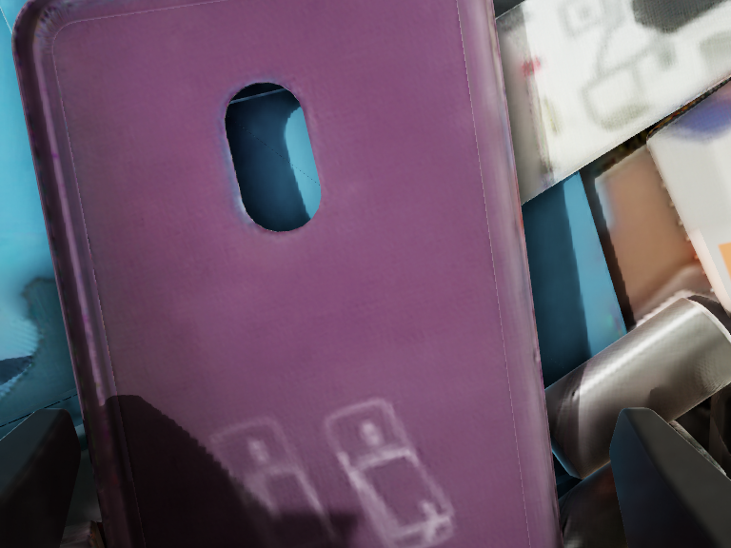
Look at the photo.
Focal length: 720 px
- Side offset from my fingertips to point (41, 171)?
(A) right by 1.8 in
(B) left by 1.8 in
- (B)
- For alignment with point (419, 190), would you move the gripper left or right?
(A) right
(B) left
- (A)
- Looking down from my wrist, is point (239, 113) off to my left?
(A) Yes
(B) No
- (A)
